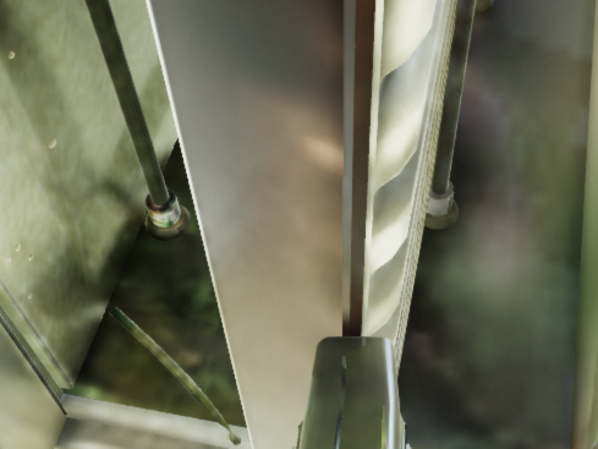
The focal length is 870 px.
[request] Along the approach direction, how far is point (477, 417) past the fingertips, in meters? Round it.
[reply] Point (477, 417) is 0.14m ahead.
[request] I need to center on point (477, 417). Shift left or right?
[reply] Right, as far as I can tell.
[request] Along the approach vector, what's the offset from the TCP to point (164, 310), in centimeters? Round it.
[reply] 17cm.
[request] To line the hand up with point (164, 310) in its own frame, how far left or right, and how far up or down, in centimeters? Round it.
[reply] Move 7cm to the left and 6cm down.
